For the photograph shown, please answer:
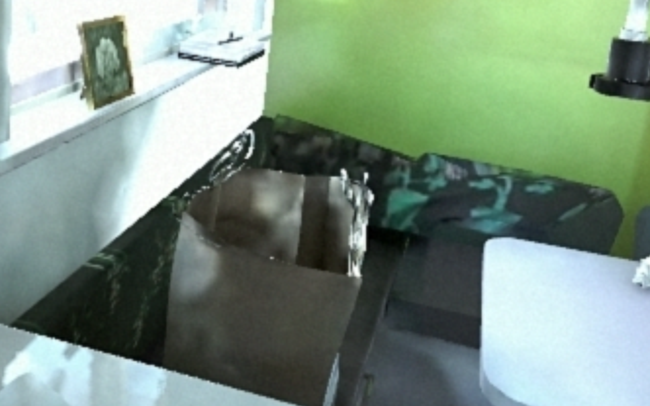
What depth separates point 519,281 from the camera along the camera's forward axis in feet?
5.83

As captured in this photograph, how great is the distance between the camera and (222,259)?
3.237ft

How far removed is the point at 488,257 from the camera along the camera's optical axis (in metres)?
1.87

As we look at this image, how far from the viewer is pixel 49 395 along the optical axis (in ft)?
2.52

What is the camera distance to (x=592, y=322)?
164.4 centimetres

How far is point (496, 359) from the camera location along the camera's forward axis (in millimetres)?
1444

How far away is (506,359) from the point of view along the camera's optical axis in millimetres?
1453

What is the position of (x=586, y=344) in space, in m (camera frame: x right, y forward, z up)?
(0.436, 1.557, -0.237)

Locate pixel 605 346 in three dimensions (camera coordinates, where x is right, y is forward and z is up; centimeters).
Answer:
(46.9, 156.2, -24.0)

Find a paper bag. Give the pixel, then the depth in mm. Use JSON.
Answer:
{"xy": [282, 273], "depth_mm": 986}

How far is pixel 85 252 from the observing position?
1.53 m
